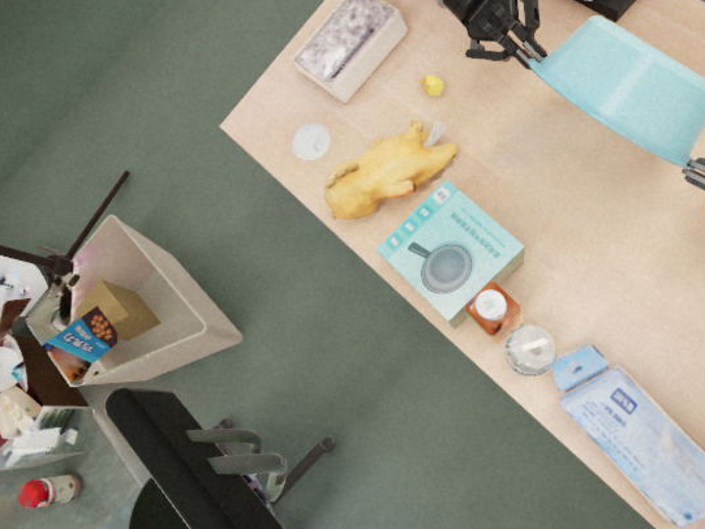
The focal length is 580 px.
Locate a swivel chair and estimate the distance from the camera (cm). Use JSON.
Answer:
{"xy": [240, 519], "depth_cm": 77.4}

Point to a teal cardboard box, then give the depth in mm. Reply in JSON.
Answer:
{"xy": [435, 246], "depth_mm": 841}

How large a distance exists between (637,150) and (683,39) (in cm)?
19.6

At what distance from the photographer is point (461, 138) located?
38.15 inches

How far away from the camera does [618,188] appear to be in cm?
88.1

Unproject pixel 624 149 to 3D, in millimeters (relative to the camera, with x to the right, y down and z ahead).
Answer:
(417, -177, 891)

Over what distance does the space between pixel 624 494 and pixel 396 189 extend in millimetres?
524

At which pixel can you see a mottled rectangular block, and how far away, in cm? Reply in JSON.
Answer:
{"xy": [321, 63], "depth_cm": 103.2}

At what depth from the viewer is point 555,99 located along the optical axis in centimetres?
93.9

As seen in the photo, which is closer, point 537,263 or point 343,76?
point 537,263

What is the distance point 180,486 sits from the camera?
2.502 feet

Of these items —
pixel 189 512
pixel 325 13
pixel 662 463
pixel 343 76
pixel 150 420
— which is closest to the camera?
pixel 662 463

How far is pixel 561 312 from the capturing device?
86.3 centimetres

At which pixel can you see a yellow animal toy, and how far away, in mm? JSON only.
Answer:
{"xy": [369, 186], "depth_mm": 896}

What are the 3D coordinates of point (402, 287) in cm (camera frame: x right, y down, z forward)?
(8.0, 3.7, 93.9)

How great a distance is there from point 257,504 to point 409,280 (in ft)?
1.28

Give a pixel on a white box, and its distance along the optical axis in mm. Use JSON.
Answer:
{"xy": [381, 47], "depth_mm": 1028}

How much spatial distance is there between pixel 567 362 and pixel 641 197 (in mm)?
280

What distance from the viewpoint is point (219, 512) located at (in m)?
0.75

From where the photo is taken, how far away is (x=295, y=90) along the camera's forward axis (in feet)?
3.56

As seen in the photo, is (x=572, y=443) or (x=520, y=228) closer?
(x=572, y=443)

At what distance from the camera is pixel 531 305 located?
87.7cm

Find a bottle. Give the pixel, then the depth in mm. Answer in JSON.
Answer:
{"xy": [52, 493], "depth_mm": 1789}
